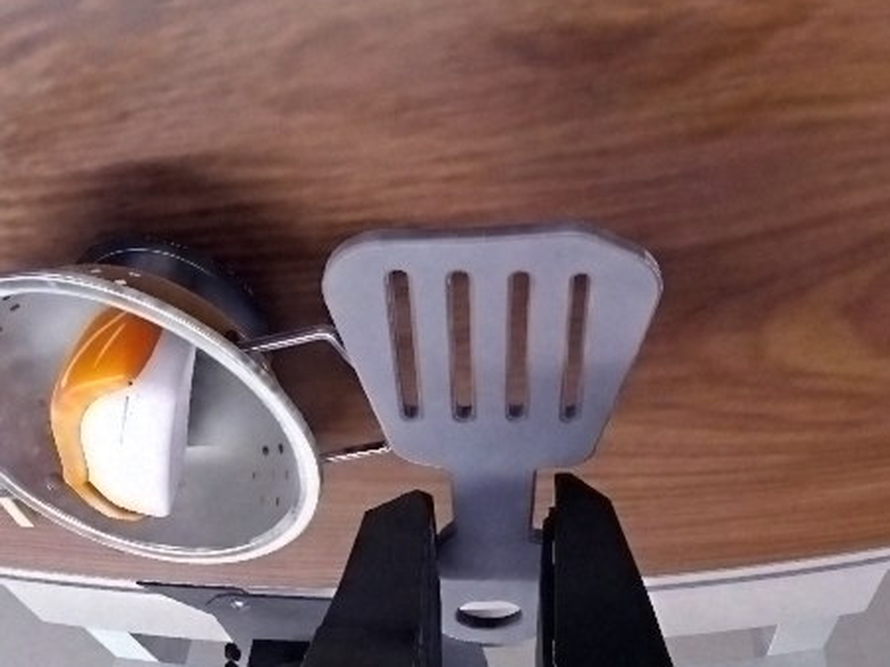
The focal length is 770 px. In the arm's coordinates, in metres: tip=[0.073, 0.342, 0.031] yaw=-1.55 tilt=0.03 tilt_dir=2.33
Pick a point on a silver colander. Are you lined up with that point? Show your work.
Silver colander: at (168, 287)
Where the gripper would land: (500, 275)
Error right in the picture ≈ -0.065 m
Error up in the picture ≈ 0.016 m
Picture right, in the arm's axes = (cos(yaw), sin(yaw)) = (cos(-1.55), sin(-1.55)) = (0.021, -1.000)
Picture up, in the arm's axes = (-sin(yaw), cos(yaw)) = (1.000, 0.021)
Move = error right × picture right + error up × picture up = -0.065 × (0.021, -1.000) + 0.016 × (1.000, 0.021) = (0.015, 0.065) m
Goal = tip + move = (0.073, 0.342) + (0.015, 0.065) = (0.088, 0.407) m
Length of the move = √(0.015² + 0.065²) = 0.067 m
Lined up (within 0.02 m)? 0.067 ≥ 0.02, so no
